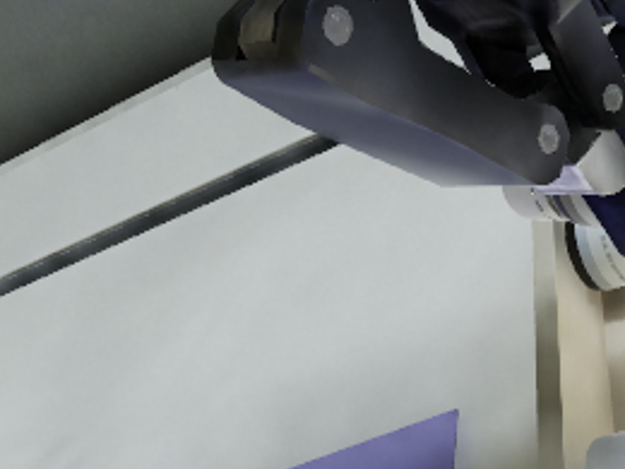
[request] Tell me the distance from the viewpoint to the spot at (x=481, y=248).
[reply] 0.388m
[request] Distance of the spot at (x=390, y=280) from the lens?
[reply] 0.406m
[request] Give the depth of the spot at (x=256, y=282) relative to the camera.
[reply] 0.461m
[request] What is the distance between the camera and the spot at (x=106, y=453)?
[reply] 0.431m
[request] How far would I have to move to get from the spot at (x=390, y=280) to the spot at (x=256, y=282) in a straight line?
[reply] 0.072m
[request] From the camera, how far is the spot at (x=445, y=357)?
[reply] 0.356m
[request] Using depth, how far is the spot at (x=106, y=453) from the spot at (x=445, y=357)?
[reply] 0.137m
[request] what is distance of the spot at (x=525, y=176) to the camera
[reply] 0.209m
